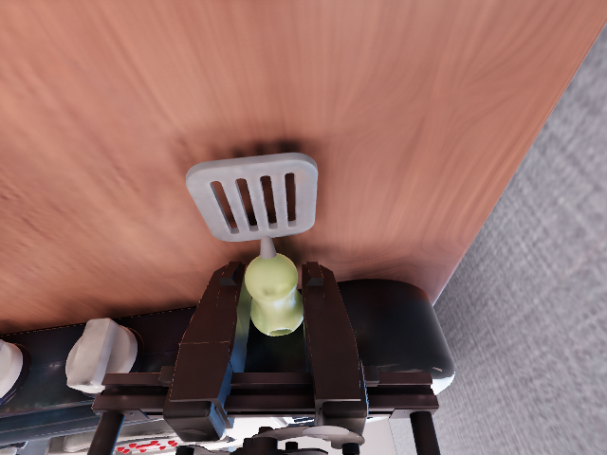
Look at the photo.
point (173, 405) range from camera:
90 millimeters.
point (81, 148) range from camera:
84 millimeters.
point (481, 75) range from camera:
83 millimeters.
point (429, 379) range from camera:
101 millimeters.
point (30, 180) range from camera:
90 millimeters.
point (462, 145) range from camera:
101 millimeters.
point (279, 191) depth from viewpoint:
89 millimeters.
